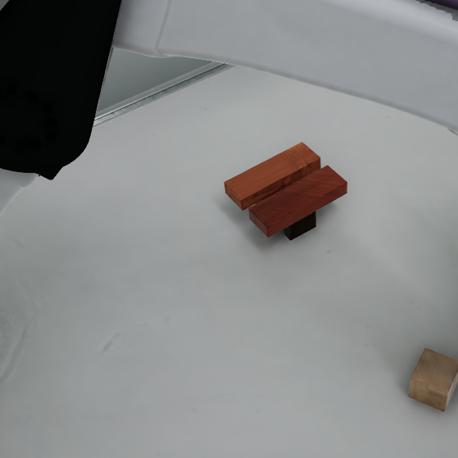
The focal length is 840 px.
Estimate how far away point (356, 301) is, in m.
0.712
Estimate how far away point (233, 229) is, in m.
0.778
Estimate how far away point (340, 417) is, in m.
0.637
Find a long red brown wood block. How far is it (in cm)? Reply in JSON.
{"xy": [310, 197], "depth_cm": 73.9}
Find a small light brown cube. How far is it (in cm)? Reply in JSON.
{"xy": [430, 379], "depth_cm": 62.2}
